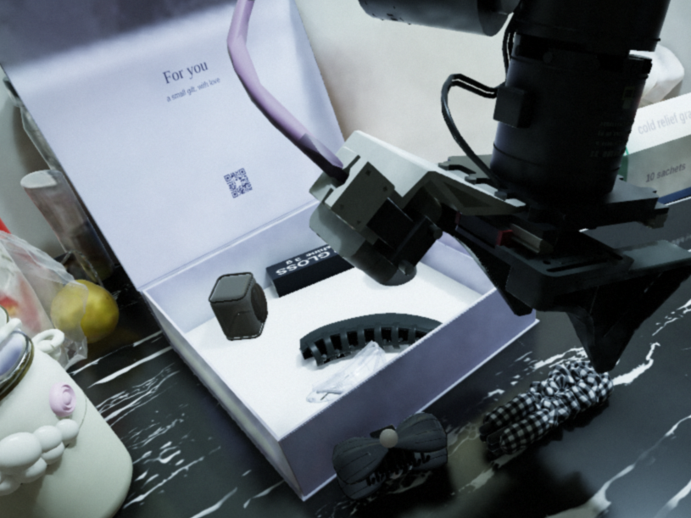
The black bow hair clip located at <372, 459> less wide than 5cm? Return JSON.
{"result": true}
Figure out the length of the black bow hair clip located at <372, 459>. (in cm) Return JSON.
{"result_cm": 7.0}
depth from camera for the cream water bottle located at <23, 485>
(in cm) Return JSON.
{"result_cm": 31.2}
